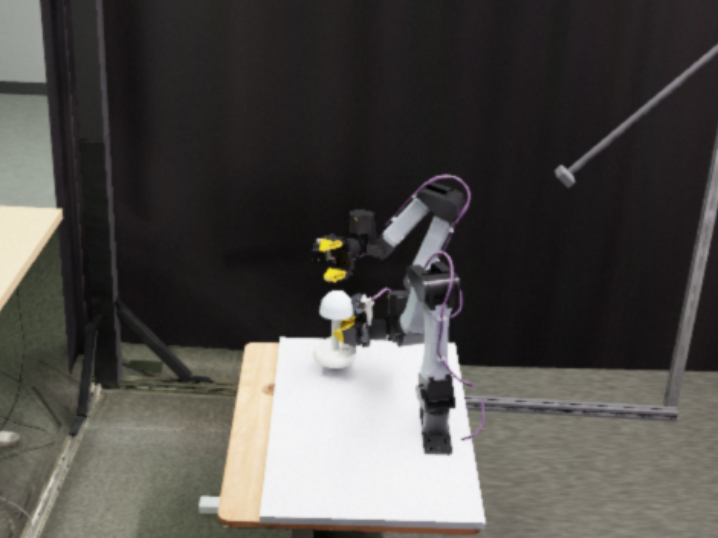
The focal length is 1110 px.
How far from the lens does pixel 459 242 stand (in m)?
4.012

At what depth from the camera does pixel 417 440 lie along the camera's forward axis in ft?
8.944

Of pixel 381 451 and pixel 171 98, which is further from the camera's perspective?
pixel 171 98

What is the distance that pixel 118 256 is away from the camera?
13.447ft

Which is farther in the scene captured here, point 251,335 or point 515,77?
point 251,335

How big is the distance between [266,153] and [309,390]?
48.89 inches

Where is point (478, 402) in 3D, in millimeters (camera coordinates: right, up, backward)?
(427, -476, -3940)

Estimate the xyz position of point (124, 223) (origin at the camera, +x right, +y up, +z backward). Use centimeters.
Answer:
(-85.5, 16.4, -404.2)

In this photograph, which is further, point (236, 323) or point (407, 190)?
point (236, 323)

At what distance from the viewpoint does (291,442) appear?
2.696 metres

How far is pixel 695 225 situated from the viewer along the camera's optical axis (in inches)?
158.20

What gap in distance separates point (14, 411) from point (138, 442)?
1.565 feet

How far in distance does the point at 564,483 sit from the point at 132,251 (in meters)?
1.758

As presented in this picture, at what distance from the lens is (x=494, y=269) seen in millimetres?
4036

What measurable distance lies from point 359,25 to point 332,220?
71.6cm

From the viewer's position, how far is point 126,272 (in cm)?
412.7

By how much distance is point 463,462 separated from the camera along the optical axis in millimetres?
2654

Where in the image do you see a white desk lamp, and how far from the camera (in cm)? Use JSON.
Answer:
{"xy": [330, 349], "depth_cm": 297.9}
